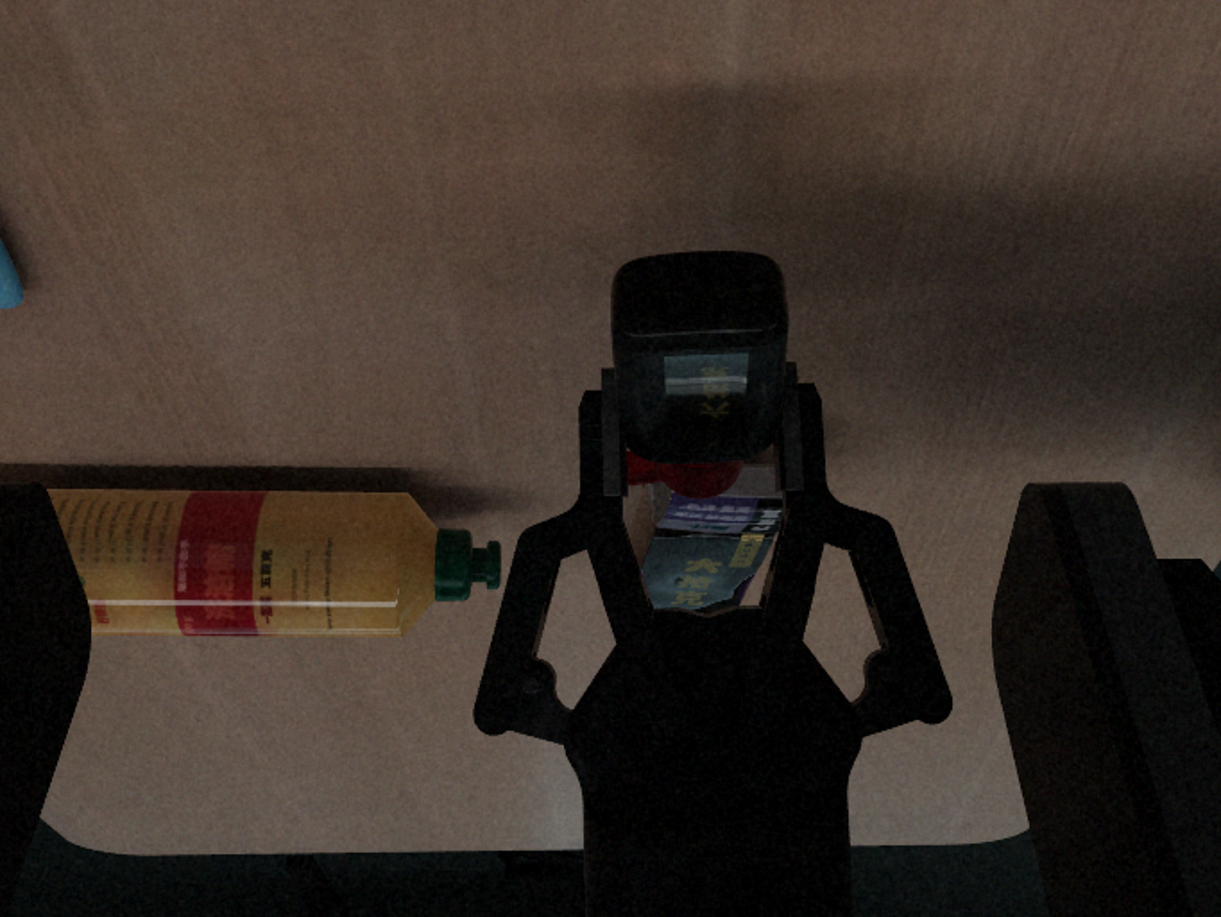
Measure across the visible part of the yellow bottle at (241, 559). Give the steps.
True span ≈ 5.8 cm
Edges: (241, 635), (242, 490)
Span in the image = sqrt((242 - 241)^2 + (635 - 490)^2) = 145 px
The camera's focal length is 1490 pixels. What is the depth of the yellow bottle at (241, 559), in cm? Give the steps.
Distance = focal length * true span / span in the image = 1490 * 5.8 / 145 = 59.6 cm
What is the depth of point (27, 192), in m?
0.472
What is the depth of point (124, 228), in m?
0.488
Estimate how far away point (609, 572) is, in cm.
42.6
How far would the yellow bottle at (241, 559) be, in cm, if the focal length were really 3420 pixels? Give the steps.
Distance = focal length * true span / span in the image = 3420 * 5.8 / 145 = 136.8 cm
